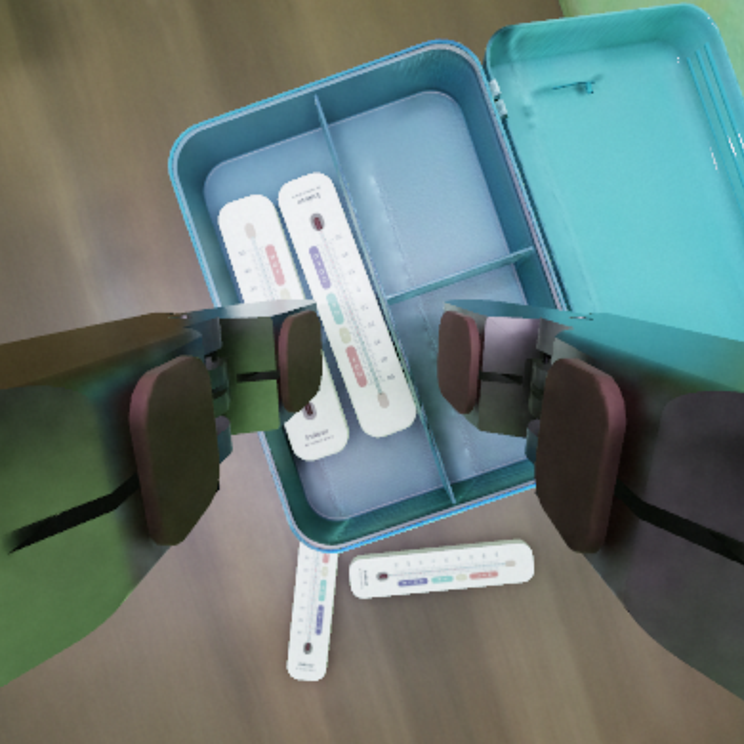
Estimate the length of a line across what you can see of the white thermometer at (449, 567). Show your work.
Physical size ~ 14.3 cm
Edges: (349, 577), (531, 559)
Size in pixels = sqrt((531 - 349)**2 + (577 - 559)**2) = 183 px
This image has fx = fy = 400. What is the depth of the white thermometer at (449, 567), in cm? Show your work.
Distance from the camera = focal length * physical size / size in pixels = 400 * 14.3 / 183 = 31.3 cm
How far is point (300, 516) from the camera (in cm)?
20.3
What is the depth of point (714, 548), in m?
0.047
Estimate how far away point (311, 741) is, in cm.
32.3
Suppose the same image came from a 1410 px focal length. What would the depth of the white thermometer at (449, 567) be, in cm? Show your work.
Distance from the camera = focal length * physical size / size in pixels = 1410 * 14.3 / 183 = 110.2 cm
